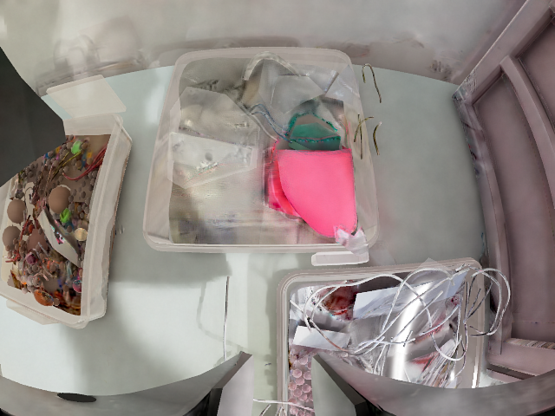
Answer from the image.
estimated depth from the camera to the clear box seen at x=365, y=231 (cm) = 16.0
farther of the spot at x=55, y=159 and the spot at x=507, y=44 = spot at x=55, y=159
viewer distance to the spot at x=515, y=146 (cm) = 15.4
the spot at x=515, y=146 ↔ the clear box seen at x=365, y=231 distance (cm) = 16.4
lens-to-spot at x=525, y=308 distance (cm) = 13.2
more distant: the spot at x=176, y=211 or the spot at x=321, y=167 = spot at x=176, y=211
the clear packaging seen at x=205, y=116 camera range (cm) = 16.7
